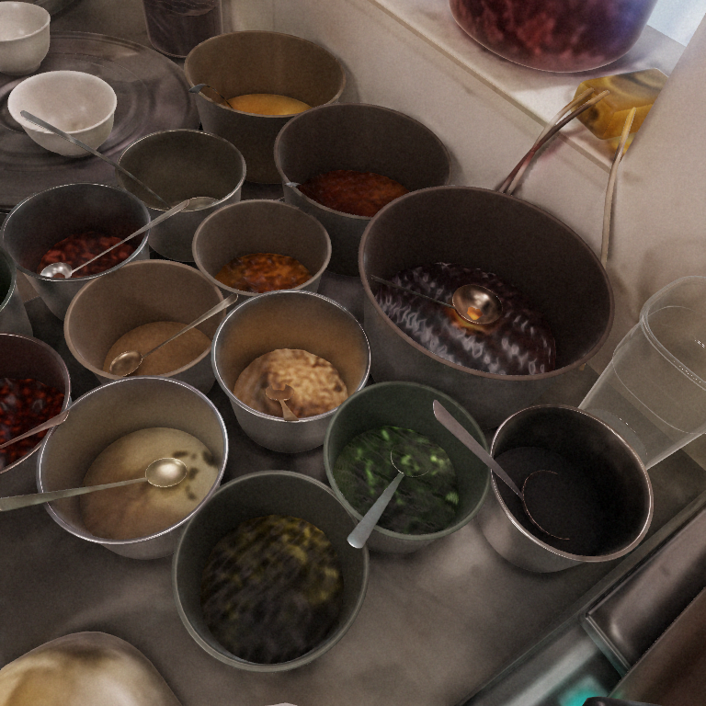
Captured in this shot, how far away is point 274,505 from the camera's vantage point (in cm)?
47.4

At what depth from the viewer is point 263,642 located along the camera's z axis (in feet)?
1.412

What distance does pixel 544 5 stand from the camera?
541mm

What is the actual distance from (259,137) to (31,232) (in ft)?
0.891

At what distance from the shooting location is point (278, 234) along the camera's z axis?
25.23 inches

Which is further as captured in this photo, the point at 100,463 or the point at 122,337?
the point at 122,337

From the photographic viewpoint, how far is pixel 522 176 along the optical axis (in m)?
0.602

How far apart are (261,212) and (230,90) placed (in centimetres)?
28.9

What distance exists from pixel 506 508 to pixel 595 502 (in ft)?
0.422

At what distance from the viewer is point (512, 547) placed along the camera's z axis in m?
0.478

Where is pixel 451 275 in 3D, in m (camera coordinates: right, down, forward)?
(0.110, -0.087, 0.650)

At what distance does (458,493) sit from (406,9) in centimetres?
52.4

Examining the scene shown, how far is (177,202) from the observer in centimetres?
72.2

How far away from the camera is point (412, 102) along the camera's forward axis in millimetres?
682

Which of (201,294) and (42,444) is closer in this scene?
(42,444)

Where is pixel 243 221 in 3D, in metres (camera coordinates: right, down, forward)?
(-0.117, -0.141, 0.621)

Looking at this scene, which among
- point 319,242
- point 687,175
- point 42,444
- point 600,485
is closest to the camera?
point 42,444

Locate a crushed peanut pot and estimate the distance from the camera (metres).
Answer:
[335, 345], 0.570 metres
